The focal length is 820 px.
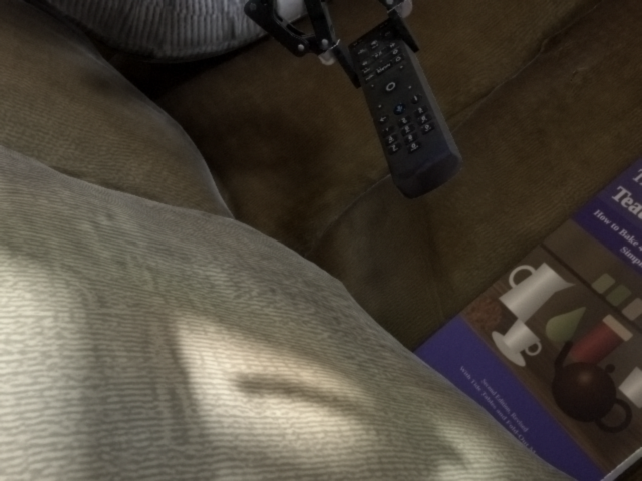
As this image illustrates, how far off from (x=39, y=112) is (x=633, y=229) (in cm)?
43.4

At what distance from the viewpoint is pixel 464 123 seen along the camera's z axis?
722 millimetres

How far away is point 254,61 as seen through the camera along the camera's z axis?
2.949ft

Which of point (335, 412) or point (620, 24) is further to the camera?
point (620, 24)

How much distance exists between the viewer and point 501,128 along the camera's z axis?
685 millimetres

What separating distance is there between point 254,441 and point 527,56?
1.810 feet

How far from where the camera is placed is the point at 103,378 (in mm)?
283

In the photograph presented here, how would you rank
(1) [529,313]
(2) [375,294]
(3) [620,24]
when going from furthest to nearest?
(3) [620,24], (2) [375,294], (1) [529,313]

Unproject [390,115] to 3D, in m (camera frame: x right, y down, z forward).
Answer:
(0.050, -0.089, 0.584)

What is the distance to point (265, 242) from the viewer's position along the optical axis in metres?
0.493

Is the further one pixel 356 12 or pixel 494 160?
pixel 356 12

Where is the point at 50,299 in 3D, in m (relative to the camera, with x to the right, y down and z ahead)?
(-0.101, 0.022, 0.307)

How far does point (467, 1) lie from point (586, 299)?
363 mm

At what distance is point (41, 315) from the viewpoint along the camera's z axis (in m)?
0.298

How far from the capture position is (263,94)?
2.821 ft

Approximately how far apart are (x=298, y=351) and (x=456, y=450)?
0.081m

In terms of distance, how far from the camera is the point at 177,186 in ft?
2.237
